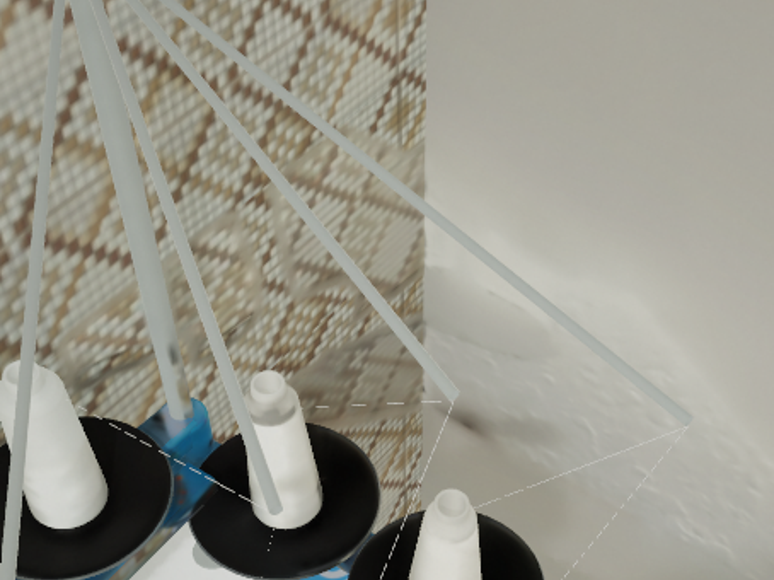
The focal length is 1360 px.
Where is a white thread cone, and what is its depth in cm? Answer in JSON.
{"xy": [450, 527], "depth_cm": 79.0}
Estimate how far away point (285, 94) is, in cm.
59.3
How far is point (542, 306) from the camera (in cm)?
53.5
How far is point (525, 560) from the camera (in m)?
0.920
